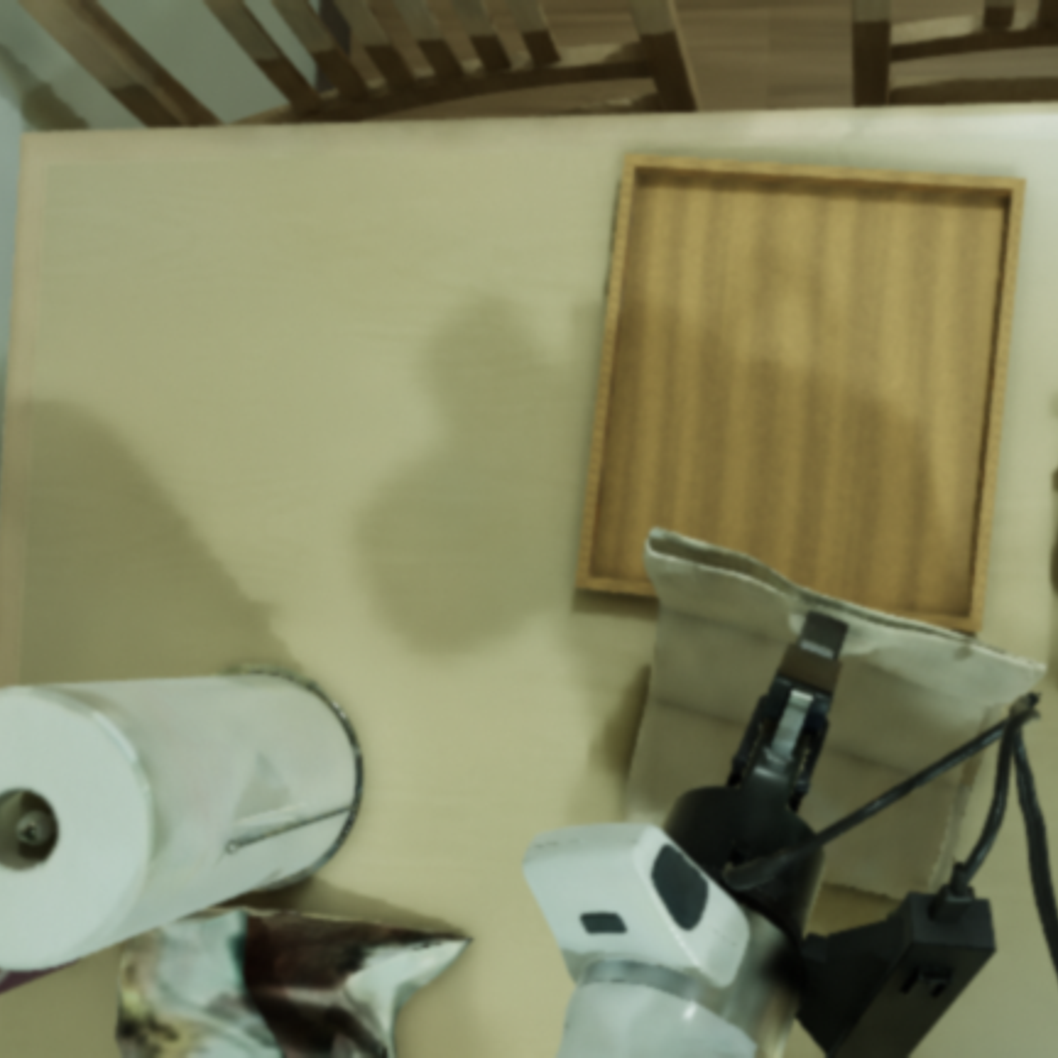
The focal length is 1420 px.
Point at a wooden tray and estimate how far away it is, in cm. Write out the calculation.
Pixel: (625, 192)
Opposite edges: (584, 575), (631, 166)
Apparent size = √((631 - 584)² + (575 - 166)²) = 412 px
Real size ≈ 28.3 cm
Distance = focal length · real size / apparent size = 1420 · 28.3 / 412 = 97.5 cm
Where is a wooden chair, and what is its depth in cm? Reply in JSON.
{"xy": [348, 101], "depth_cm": 129.0}
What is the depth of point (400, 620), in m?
1.002
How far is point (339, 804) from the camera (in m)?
0.962
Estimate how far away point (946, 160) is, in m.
0.968
